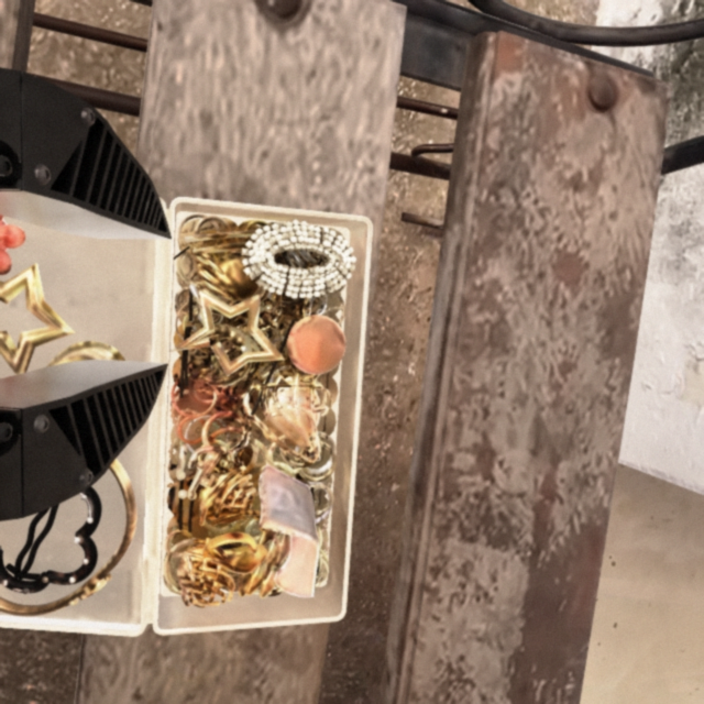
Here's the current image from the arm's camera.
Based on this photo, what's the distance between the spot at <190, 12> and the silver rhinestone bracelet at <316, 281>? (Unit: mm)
108 millimetres

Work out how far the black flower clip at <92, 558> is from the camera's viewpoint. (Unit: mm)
213 millimetres

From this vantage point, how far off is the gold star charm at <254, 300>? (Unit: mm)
225 millimetres

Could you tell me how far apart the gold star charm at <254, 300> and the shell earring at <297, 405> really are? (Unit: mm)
43 millimetres

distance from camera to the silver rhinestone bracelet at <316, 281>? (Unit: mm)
225 millimetres

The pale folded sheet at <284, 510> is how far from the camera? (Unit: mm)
230 millimetres

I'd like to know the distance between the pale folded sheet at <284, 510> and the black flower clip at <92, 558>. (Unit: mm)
68 millimetres

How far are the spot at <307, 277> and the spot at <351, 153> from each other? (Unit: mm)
57 millimetres

